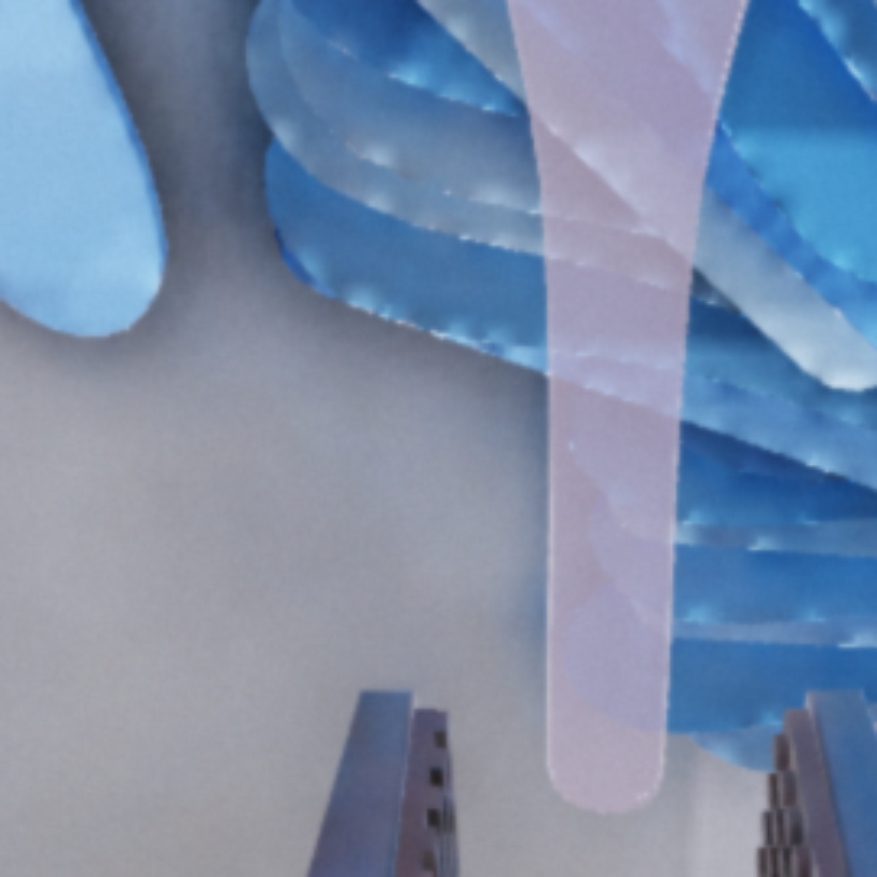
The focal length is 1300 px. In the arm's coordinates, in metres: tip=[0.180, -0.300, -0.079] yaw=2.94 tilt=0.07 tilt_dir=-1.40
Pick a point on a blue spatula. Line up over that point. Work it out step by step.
Blue spatula: pixel (24, 53)
Where the gripper would land: (608, 670)
Gap right in the image ≈ -0.049 m
Gap up in the image ≈ 0.061 m
Image right, in the arm's axes = (cos(yaw), sin(yaw)) = (cos(2.94), sin(2.94)) = (-0.980, 0.200)
Image up, in the arm's axes = (-sin(yaw), cos(yaw)) = (-0.200, -0.980)
Move = gap right × image right + gap up × image up = -0.049 × (-0.980, 0.200) + 0.061 × (-0.200, -0.980) = (0.036, -0.070) m
Target = tip + move = (0.180, -0.300) + (0.036, -0.070) = (0.216, -0.370) m
Length of the move = √(0.036² + (-0.070)²) = 0.079 m
Lined up before moving (within 0.02 m)? 0.079 ≥ 0.02, so no
